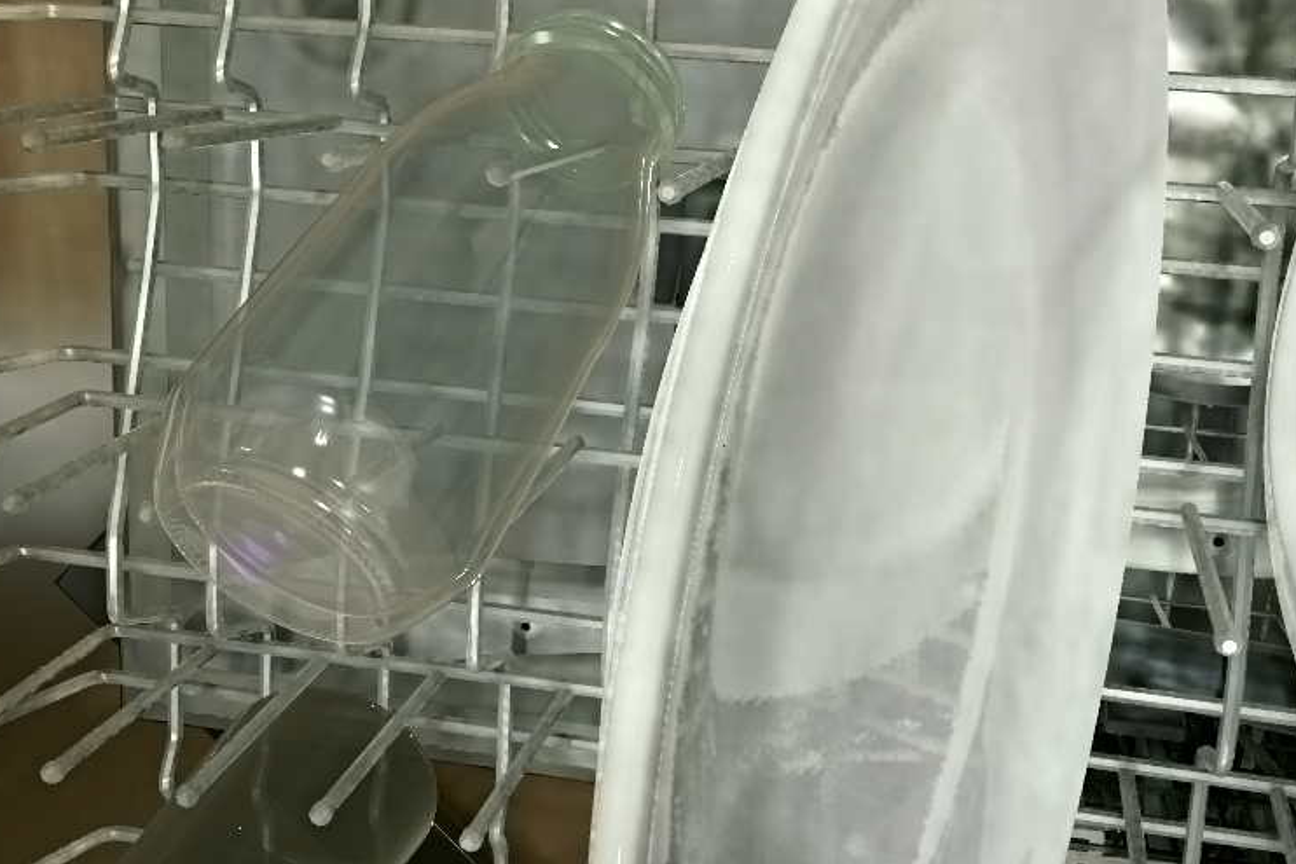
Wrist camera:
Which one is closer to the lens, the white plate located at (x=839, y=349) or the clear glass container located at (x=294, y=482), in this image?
the white plate
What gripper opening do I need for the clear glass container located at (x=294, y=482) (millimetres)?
approx. 69 mm
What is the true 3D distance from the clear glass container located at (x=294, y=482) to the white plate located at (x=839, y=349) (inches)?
approx. 6.4 in
